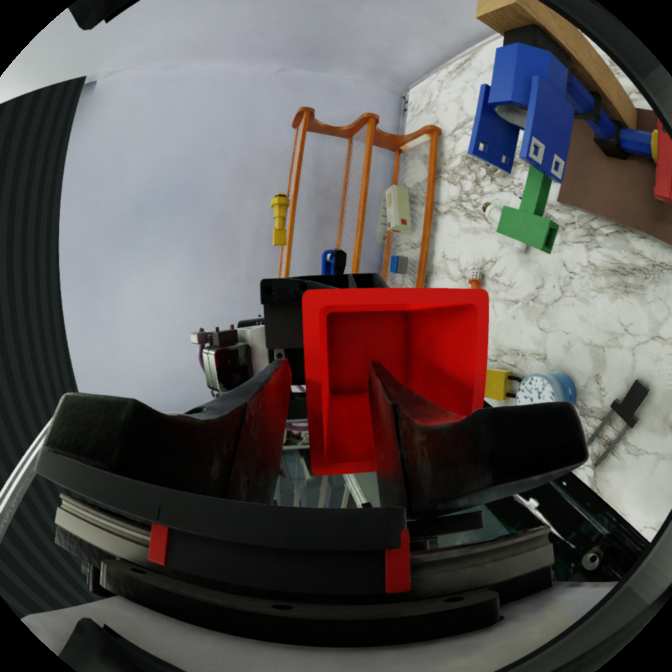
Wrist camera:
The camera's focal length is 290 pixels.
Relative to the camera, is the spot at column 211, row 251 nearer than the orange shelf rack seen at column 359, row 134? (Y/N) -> N
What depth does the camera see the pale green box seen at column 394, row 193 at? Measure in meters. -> Approx. 0.615 meters
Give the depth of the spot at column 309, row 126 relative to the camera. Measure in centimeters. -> Approx. 57.0 centimeters
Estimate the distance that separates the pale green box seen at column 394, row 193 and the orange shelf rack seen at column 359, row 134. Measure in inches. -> Approx. 6.5 inches
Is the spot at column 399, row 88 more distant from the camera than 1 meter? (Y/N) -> N
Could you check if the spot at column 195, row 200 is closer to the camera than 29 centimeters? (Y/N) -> N
